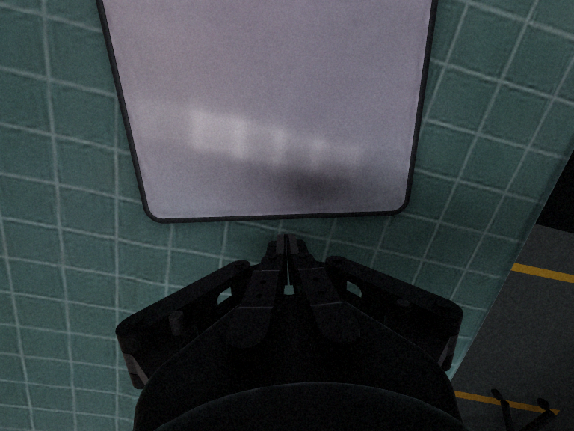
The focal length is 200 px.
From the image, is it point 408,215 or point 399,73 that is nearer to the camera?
point 399,73

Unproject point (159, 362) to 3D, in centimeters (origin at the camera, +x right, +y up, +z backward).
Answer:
(-4.1, -4.8, -6.5)

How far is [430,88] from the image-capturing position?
0.156 metres

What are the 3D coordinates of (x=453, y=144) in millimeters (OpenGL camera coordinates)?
(138, 59, -168)

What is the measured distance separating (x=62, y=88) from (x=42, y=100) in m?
0.019

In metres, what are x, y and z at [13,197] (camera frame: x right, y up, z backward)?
(-0.229, 0.015, -0.169)

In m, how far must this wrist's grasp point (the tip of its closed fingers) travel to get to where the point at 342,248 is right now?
0.064

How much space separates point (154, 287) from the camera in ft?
0.643

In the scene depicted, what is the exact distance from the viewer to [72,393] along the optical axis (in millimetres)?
230

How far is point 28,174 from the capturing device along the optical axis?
0.164 meters

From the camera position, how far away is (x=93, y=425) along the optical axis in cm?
24.5

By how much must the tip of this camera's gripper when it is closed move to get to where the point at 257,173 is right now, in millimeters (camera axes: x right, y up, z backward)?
(-24, 60, -10)

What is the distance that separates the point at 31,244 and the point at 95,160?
103 mm

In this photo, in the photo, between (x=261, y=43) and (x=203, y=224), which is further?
(x=203, y=224)

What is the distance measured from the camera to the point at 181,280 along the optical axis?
195mm

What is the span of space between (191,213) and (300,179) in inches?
3.81

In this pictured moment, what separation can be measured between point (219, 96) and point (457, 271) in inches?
10.54

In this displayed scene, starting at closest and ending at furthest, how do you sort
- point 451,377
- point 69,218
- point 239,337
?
point 239,337, point 69,218, point 451,377

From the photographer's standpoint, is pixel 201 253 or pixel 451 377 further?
pixel 451 377

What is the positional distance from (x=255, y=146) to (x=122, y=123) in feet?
0.339

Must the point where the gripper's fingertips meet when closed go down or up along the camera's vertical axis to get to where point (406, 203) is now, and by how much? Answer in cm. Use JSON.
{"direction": "up", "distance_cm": 3.6}

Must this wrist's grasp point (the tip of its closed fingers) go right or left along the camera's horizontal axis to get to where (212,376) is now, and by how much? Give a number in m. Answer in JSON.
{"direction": "left", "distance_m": 0.020}

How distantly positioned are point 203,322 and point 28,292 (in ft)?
0.780

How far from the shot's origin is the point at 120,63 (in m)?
0.141

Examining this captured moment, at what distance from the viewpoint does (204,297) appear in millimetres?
87

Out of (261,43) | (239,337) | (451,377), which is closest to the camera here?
(239,337)

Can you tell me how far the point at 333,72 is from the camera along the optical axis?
0.147m
